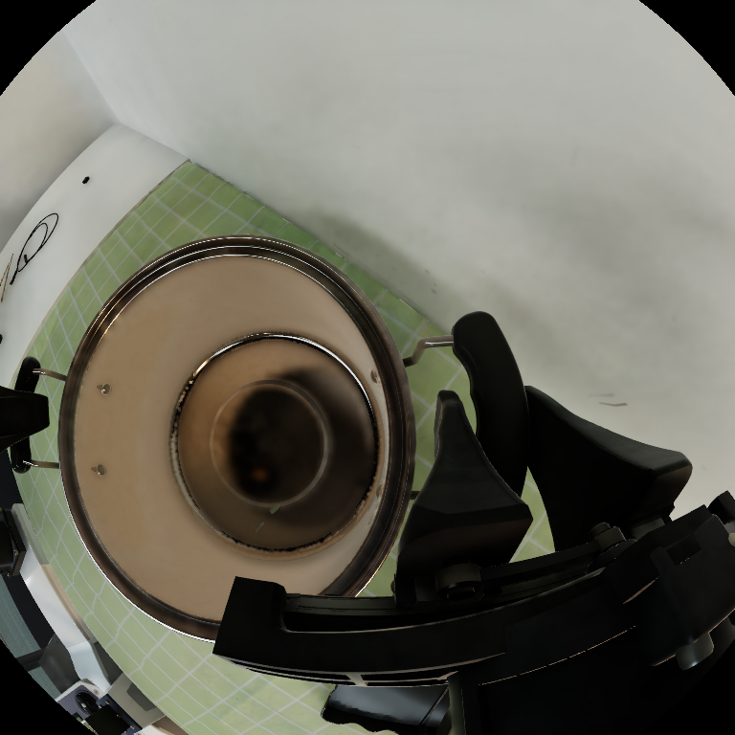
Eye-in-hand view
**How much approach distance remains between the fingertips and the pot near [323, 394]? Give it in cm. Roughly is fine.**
12cm.

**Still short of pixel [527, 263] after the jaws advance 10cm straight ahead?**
No.

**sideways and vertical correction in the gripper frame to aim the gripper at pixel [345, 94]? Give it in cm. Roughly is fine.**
Left 6cm / up 14cm.

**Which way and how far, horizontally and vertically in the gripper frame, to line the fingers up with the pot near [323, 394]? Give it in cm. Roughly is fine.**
Left 9cm / down 7cm.

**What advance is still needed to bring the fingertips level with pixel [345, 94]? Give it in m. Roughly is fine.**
0.08m.

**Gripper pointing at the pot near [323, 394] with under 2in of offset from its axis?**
No.

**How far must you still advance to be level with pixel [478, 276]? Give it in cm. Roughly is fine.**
9cm.

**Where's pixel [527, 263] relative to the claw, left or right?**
Right.

